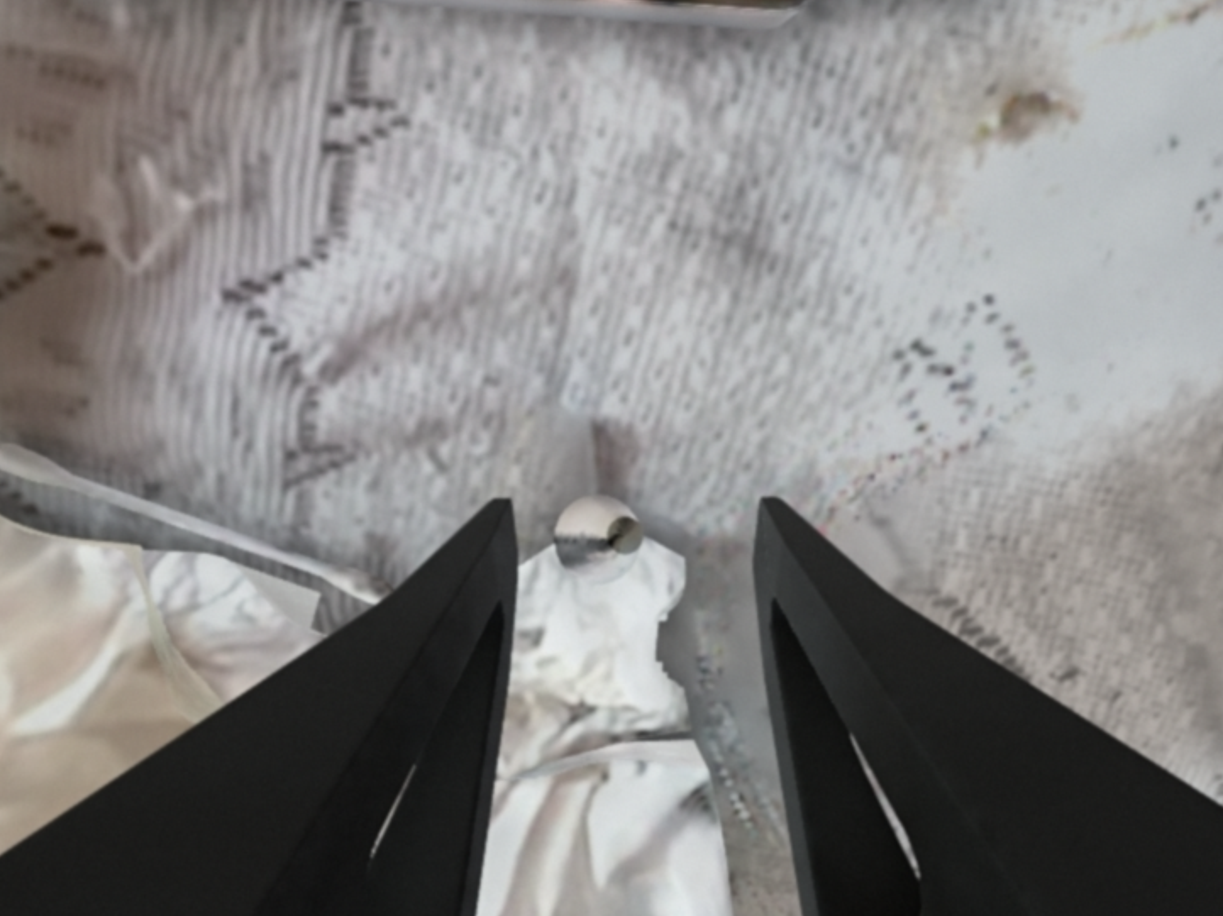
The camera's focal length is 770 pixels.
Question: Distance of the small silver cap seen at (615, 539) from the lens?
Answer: 12.0 centimeters

